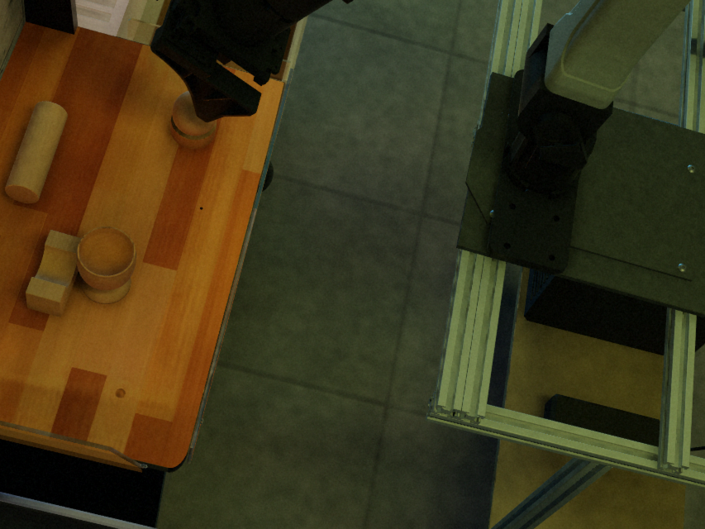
**Roughly how far is the wooden cup seen at [103, 283] from the pale wooden block seen at [56, 261] in the actual scene?
(A) 123 mm (B) 58 mm (C) 27 mm**
B

**Say the depth of the pale wooden cylinder seen at [51, 128].
(A) 713 mm (B) 1031 mm (C) 2156 mm (D) 1491 mm**
B

**Compared with pixel [308, 84], is the wooden cup seen at [103, 283] farther from the camera?
(A) Yes (B) No**
B

**How far does the camera sit from the pale wooden block seen at [56, 261]?
(A) 985 mm (B) 2033 mm**
A

**Depth comparison between pixel [557, 229] and pixel [198, 510]: which is farther?
(A) pixel [557, 229] (B) pixel [198, 510]**
B

**What depth would a depth sensor at the camera report for pixel [88, 347]?
(A) 4486 mm (B) 2093 mm (C) 977 mm (D) 9615 mm**
C

**i need the depth for pixel [516, 78]
(A) 616 mm (B) 1090 mm**
B

